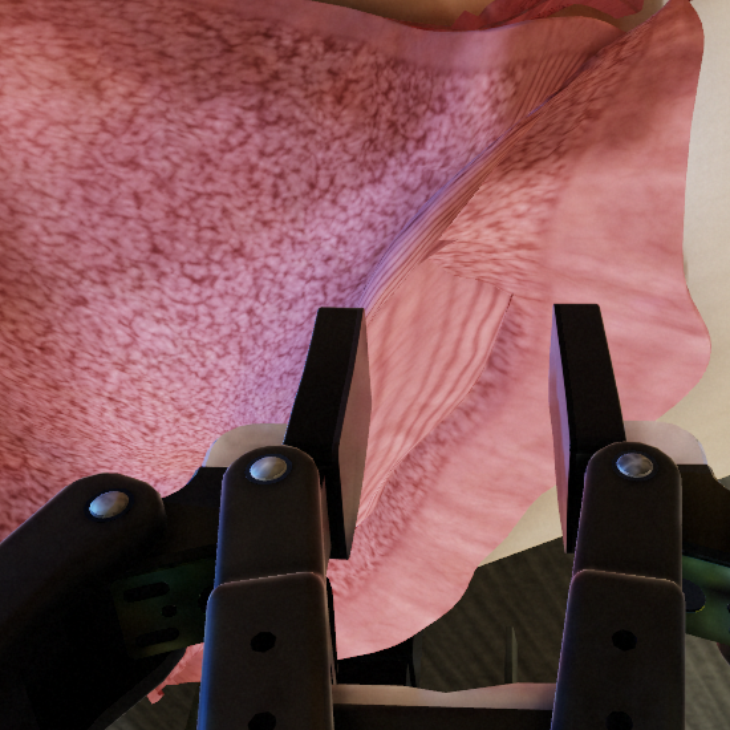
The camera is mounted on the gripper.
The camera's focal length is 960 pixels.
farther target (the spot at (639, 436), the spot at (442, 595)) - the spot at (442, 595)
the spot at (716, 481) depth - 124 mm
camera depth of the spot at (32, 20) - 253 mm
depth at the spot at (0, 418) - 343 mm
the spot at (410, 527) / the spot at (0, 418) distance - 144 mm
lens-to-spot at (410, 527) distance - 351 mm
depth of the spot at (424, 449) - 331 mm
